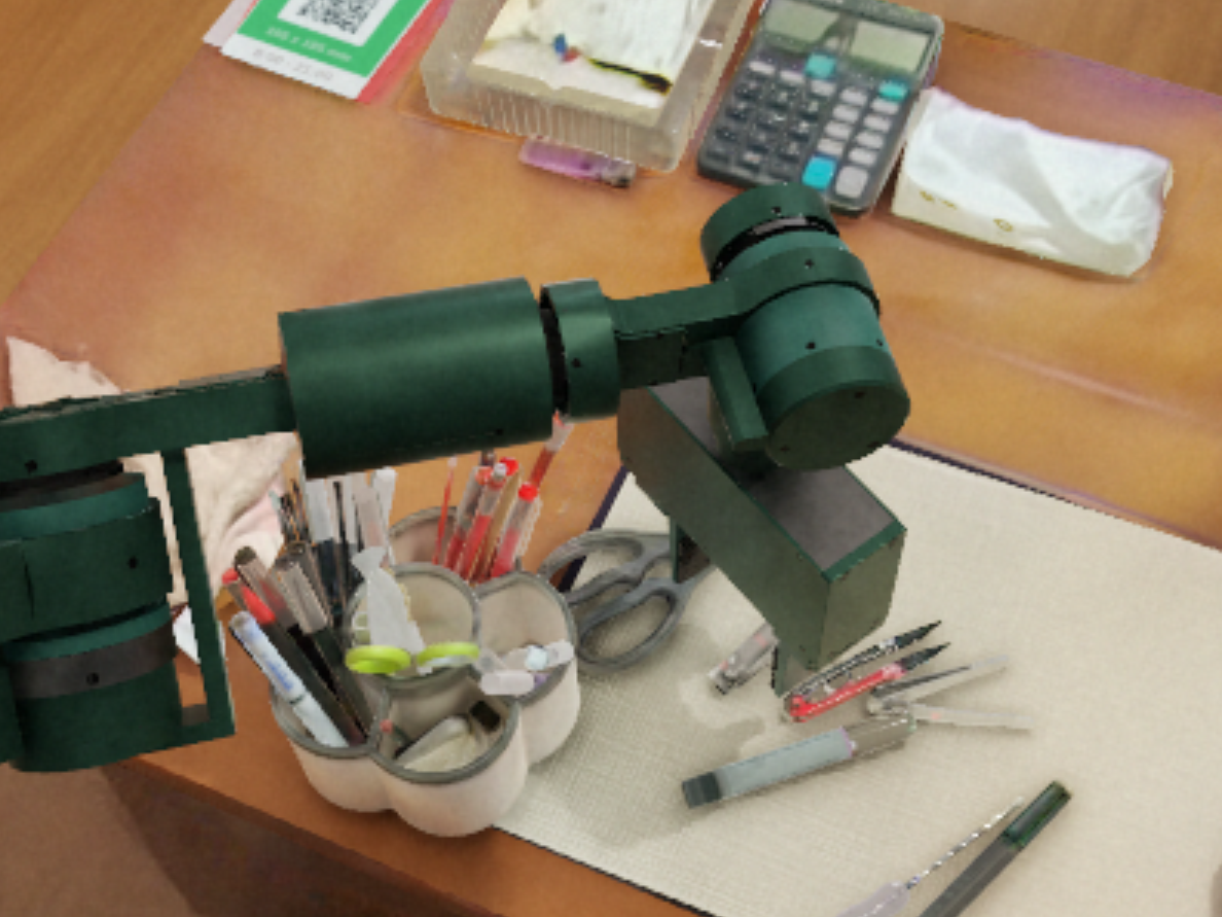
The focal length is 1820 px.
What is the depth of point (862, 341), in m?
0.631
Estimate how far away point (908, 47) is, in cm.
118.3
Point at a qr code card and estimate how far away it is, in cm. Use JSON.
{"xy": [340, 7], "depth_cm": 127.0}
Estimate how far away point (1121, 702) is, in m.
0.973
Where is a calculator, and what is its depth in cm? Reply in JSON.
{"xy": [797, 81], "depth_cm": 118.6}
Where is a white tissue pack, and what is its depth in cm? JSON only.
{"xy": [1022, 189], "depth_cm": 111.3}
